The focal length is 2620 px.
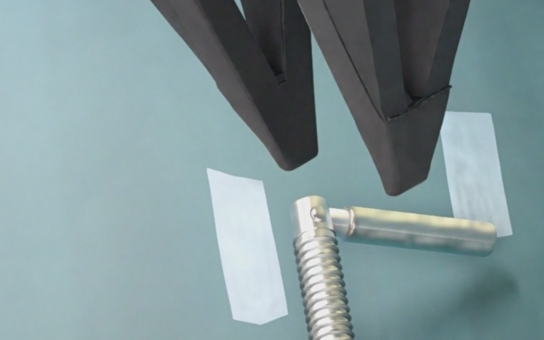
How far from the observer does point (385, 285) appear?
0.833 metres

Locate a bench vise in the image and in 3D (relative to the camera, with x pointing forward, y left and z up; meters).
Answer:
(479, 236), at (0.820, -0.065, -0.021)

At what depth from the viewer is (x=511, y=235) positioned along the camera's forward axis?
2.765 ft

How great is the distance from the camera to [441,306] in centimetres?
82.8

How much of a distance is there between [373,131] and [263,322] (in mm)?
187

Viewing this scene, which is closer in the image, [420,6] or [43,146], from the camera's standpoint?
[420,6]

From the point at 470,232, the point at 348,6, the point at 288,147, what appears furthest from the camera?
the point at 470,232

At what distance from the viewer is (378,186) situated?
2.800 ft

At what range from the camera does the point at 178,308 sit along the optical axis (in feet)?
2.718

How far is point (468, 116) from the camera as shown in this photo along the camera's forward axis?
868mm

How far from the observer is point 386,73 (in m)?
0.636

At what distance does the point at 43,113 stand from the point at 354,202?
0.357ft

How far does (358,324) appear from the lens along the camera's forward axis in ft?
2.706

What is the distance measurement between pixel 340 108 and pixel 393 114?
0.738 ft

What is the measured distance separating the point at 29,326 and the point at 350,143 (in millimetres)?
124

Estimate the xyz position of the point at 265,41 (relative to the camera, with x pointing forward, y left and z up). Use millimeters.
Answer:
(689, 2, 34)

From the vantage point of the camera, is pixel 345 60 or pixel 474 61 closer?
pixel 345 60

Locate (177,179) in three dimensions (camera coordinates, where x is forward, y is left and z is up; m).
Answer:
(0.855, 0.031, -0.003)
